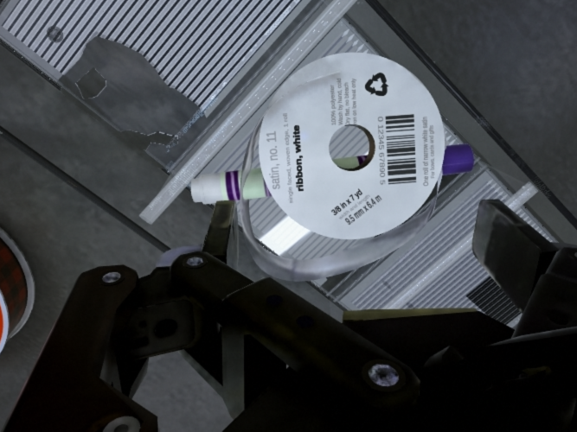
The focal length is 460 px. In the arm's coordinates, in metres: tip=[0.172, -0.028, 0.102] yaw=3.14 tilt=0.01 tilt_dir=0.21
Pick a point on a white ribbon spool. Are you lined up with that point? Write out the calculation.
White ribbon spool: pixel (356, 85)
Spot straight below the gripper: (342, 181)
Error right in the picture ≈ 0.005 m
Error up in the picture ≈ 0.041 m
Picture right, in the arm's axes = (cos(yaw), sin(yaw)) = (cos(3.14), sin(3.14)) = (-1.000, 0.002)
Picture up, in the arm's axes = (-sin(yaw), cos(yaw)) = (-0.002, -1.000)
Move = error right * picture right + error up * picture up = 0.005 * (-1.000, 0.002) + 0.041 * (-0.002, -1.000) = (-0.005, -0.041) m
Goal = tip + move = (0.172, -0.028) + (-0.005, -0.041) = (0.167, -0.069) m
Length of the move = sqrt((-0.005)^2 + (-0.041)^2) = 0.041 m
Lined up (within 0.02 m)? 0.041 >= 0.02, so no
